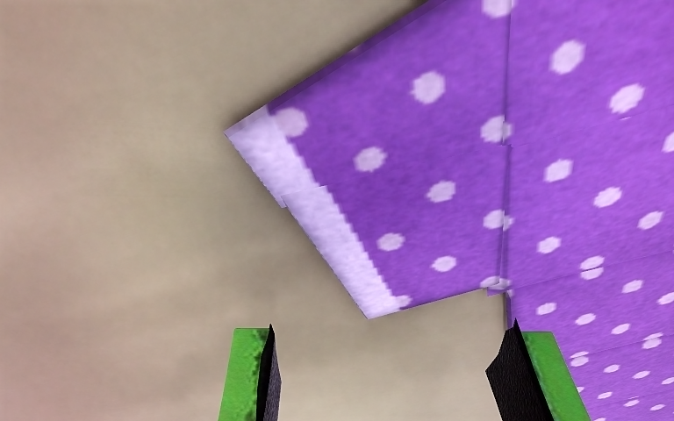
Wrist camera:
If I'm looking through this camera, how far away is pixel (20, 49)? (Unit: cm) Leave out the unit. 10.3
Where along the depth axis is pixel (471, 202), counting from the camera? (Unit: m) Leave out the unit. 0.146
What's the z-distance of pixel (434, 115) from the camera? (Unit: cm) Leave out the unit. 12.2
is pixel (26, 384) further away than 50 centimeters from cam No.
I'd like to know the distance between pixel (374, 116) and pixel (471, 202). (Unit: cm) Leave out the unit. 4.7
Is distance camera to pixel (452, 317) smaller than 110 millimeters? No.
